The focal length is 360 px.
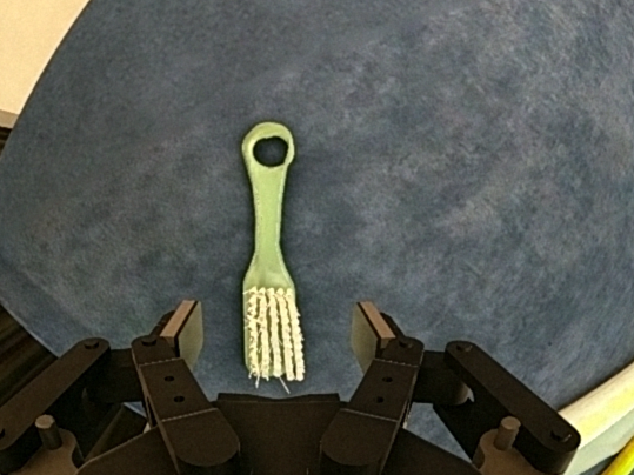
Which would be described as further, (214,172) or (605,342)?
(605,342)

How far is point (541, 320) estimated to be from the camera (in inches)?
10.10

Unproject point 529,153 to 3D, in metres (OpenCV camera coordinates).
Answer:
(0.158, -0.059, 0.228)

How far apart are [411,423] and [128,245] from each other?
24.8 centimetres

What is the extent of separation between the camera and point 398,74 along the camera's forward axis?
0.677 ft

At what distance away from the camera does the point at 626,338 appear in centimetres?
28.6

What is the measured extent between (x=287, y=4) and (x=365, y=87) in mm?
72

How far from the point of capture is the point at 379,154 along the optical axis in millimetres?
214

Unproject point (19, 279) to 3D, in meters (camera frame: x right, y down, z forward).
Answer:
(-0.214, 0.034, 0.196)

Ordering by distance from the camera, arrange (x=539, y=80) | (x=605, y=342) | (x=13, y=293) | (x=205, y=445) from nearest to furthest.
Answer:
(x=205, y=445) < (x=13, y=293) < (x=539, y=80) < (x=605, y=342)

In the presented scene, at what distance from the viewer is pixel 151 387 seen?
0.072m

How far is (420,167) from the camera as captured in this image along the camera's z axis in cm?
21.9

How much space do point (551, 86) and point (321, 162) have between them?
195 mm

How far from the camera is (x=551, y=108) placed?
225mm

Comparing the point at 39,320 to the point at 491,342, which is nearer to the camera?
the point at 39,320

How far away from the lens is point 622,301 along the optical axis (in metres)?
0.273

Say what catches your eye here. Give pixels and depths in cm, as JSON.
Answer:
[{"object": "green brush", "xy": [265, 336], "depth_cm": 20.4}, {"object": "white paper roll", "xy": [616, 417], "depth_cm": 25.1}]

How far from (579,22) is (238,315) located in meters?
0.366
